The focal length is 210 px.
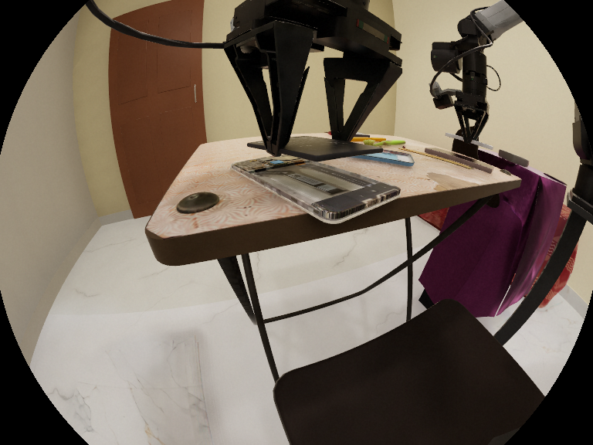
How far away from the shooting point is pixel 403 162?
210mm

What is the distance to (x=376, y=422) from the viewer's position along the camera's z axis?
165 mm

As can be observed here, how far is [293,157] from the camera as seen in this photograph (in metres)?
0.209

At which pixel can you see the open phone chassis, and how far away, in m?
[316,186], 0.140 m

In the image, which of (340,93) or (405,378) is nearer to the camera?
(340,93)

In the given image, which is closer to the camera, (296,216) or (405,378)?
(296,216)

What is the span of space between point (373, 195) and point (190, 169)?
0.657 ft

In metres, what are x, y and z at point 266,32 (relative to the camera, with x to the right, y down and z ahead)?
(-0.013, -0.085, 0.065)

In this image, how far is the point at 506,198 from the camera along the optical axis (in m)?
0.381

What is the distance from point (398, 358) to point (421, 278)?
644mm

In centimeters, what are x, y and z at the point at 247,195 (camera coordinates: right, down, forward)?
(-3.3, -1.8, 13.7)

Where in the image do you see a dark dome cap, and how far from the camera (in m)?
(194, 200), 0.119 m

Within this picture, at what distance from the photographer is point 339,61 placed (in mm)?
132

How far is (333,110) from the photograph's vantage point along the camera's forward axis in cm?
15.4

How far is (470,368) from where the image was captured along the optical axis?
0.194 meters

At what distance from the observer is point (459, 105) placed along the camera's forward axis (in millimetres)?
274

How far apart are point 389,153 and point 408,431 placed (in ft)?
1.284

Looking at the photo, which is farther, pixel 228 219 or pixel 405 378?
pixel 405 378

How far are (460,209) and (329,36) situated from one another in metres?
0.730
